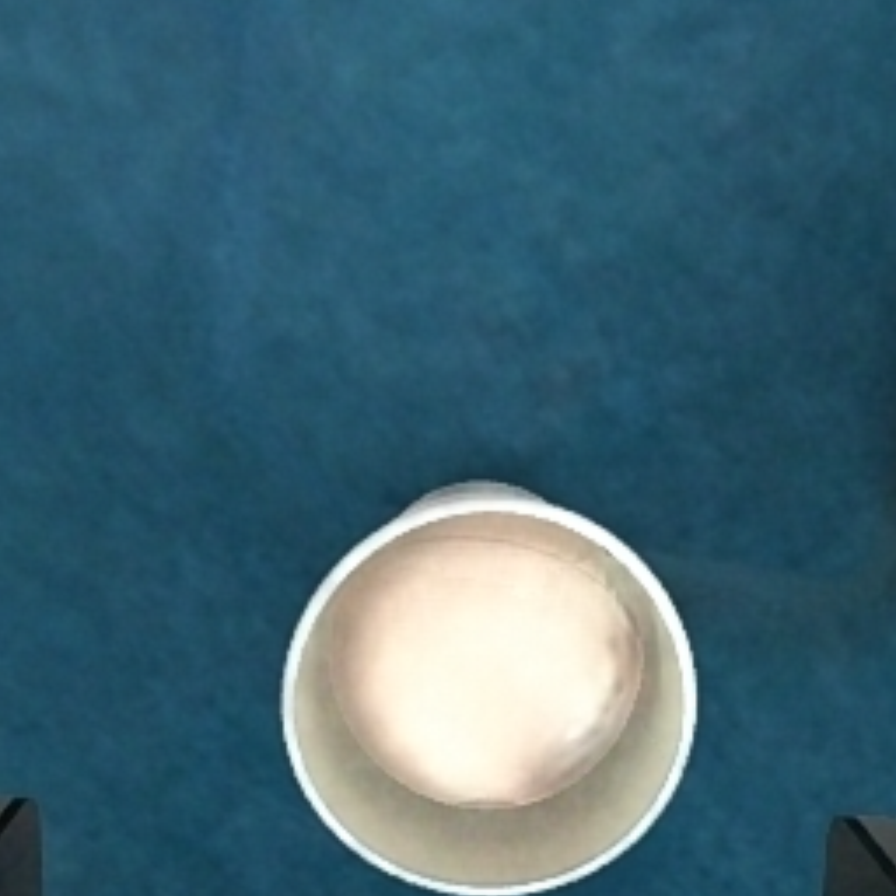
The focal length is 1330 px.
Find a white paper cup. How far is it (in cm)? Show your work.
Location: (393, 834)
Endpoints: (345, 843), (635, 553)
Span in pixels = sqrt((635 - 345)**2 + (843 - 553)**2) = 410 px
True span ~ 7.4 cm
Distance from the camera = focal length * true span / span in pixels = 1330 * 7.4 / 410 = 24.0 cm
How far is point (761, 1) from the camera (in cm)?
28.8
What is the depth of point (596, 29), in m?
0.292
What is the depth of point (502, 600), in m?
0.238
